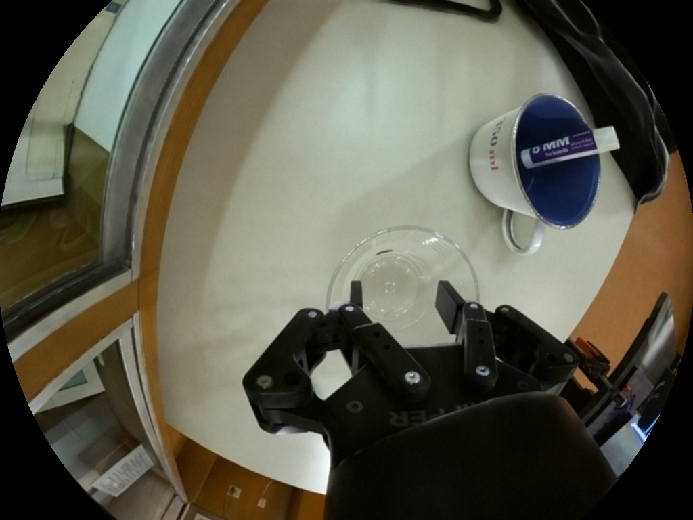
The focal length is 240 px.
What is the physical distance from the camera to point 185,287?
0.874 ft

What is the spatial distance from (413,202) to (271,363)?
185 mm

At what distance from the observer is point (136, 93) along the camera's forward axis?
77mm

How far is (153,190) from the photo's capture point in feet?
0.41

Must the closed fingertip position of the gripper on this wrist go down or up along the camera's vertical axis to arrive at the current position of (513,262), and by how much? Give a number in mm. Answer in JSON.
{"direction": "up", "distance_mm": 20}

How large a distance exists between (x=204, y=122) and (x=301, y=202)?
0.15m

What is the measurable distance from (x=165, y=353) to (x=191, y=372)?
6.1 cm

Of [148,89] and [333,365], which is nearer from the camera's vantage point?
[148,89]

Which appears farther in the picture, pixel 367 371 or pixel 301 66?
pixel 301 66

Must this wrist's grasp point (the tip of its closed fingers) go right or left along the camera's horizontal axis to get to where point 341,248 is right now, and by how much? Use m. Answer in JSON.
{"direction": "left", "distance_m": 0.042}

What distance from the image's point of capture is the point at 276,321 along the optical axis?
26.7 centimetres

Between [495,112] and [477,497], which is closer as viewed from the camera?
[477,497]

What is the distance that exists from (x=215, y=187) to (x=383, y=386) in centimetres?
24.5

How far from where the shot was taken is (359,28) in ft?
0.53

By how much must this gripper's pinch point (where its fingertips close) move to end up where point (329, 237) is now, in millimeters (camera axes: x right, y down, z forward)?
(-54, -44, 61)

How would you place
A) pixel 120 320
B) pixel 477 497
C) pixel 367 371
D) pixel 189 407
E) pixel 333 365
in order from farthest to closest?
pixel 189 407 > pixel 333 365 > pixel 120 320 > pixel 367 371 > pixel 477 497

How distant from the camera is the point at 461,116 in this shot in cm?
18.2

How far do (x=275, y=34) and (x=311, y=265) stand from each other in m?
0.26

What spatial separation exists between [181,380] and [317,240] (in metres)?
0.39

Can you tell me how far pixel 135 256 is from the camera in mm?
134

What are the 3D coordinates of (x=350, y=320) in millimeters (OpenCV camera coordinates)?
(2, 28, 109)

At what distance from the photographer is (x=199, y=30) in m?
0.08

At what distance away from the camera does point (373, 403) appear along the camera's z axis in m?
0.07

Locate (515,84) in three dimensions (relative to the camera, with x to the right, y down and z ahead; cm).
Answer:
(17.7, -18.4, 16.0)

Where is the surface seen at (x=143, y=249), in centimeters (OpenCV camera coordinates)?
(-15.8, -0.8, 14.0)

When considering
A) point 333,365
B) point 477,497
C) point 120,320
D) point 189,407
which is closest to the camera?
point 477,497

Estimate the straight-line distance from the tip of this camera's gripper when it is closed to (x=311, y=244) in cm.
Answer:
10.4
